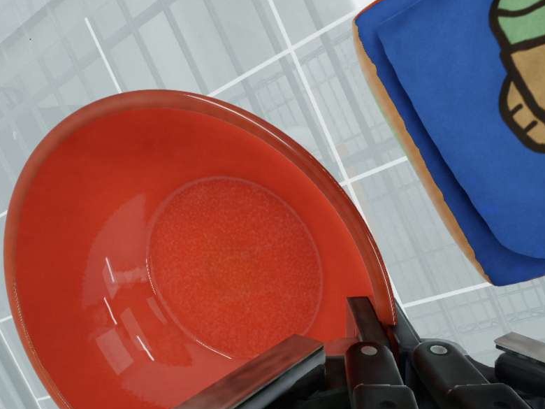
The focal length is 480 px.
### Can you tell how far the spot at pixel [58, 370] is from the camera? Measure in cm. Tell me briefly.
The spot at pixel [58, 370] sits 20.5 centimeters from the camera.

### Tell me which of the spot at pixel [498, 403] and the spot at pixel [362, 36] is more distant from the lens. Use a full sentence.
Measured from the camera, the farther of the spot at pixel [498, 403] and the spot at pixel [362, 36] is the spot at pixel [362, 36].

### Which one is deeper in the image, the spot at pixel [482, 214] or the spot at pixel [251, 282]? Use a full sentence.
As for the spot at pixel [251, 282] and the spot at pixel [482, 214], the farther away is the spot at pixel [251, 282].

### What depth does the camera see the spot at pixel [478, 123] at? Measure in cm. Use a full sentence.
The spot at pixel [478, 123] appears at a camera distance of 10.3 centimeters.

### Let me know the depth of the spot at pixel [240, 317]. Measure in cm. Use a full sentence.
Relative to the camera, the spot at pixel [240, 317] sits at a depth of 22.1 centimeters.

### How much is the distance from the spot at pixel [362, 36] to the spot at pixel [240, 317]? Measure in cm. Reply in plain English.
Straight-line distance, the spot at pixel [362, 36] to the spot at pixel [240, 317]: 14.6 centimeters.

